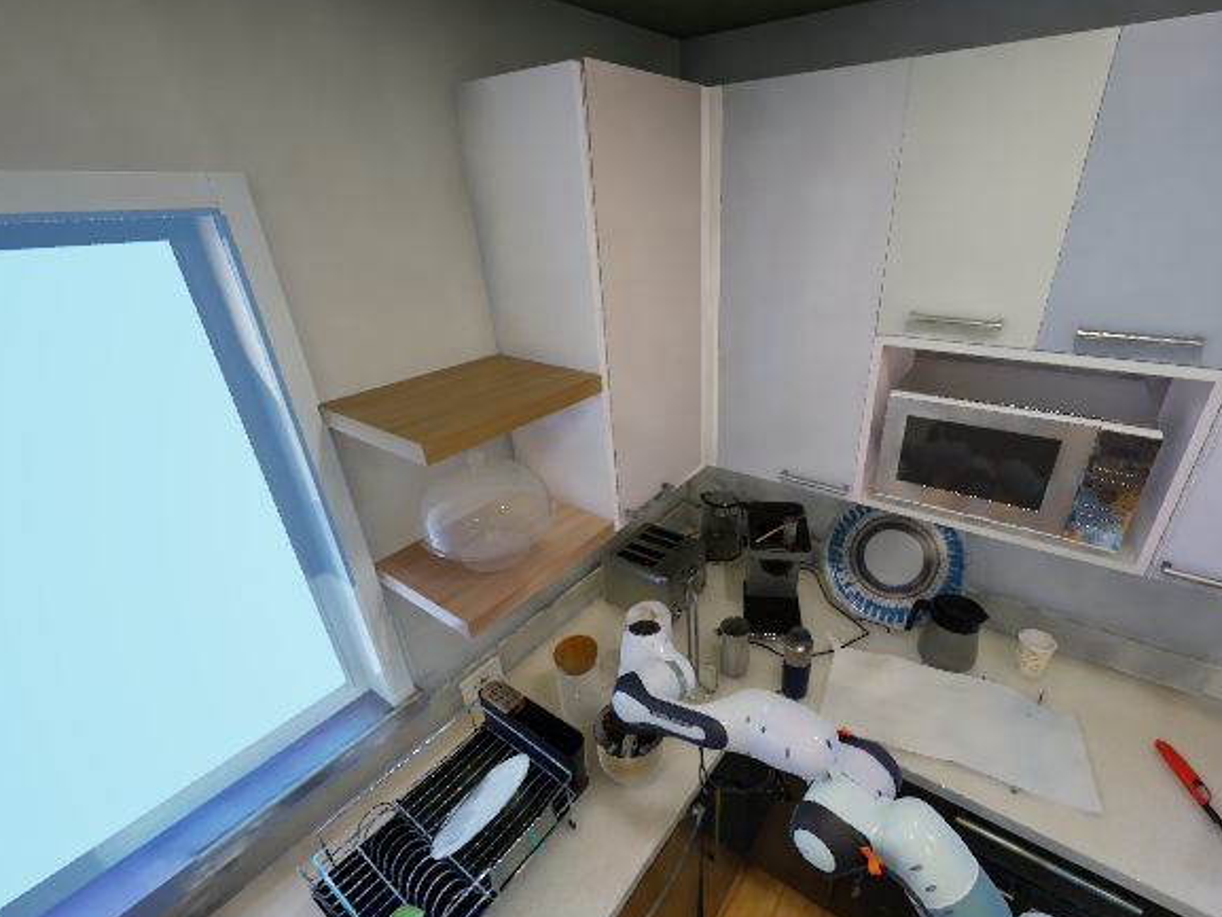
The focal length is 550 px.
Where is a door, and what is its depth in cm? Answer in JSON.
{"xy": [1208, 212], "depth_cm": 85.9}
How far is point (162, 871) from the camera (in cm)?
98.1
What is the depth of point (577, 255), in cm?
105.5
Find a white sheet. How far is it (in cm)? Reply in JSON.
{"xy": [947, 729], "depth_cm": 135.2}
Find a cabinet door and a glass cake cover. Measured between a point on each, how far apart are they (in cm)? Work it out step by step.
Cabinet door: at (634, 164), depth ≈ 107.0 cm
Glass cake cover: at (473, 507), depth ≈ 102.4 cm
Offset across the image ≈ 72.4 cm
Depth offset = 107.0 - 102.4 = 4.6 cm
Distance = sqrt(offset across the image^2 + depth offset^2) = sqrt(72.4^2 + 4.6^2) = 72.5 cm
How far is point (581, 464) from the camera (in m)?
1.294
